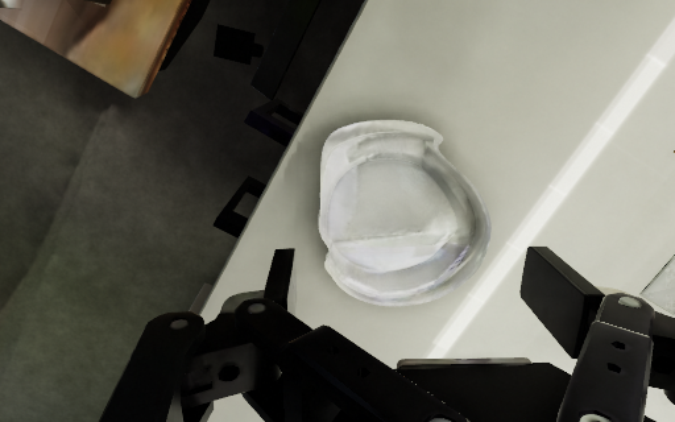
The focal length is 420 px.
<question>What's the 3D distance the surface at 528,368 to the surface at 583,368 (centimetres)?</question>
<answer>1.3</answer>
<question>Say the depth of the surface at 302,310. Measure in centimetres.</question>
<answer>22.8</answer>
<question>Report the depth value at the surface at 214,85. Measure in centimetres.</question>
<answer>100.9</answer>
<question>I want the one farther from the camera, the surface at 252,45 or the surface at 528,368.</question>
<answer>surface at 252,45</answer>
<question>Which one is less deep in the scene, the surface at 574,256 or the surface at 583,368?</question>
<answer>surface at 583,368</answer>
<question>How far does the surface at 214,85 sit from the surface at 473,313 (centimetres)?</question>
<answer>93.4</answer>
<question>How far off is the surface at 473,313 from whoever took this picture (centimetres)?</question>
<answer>23.0</answer>
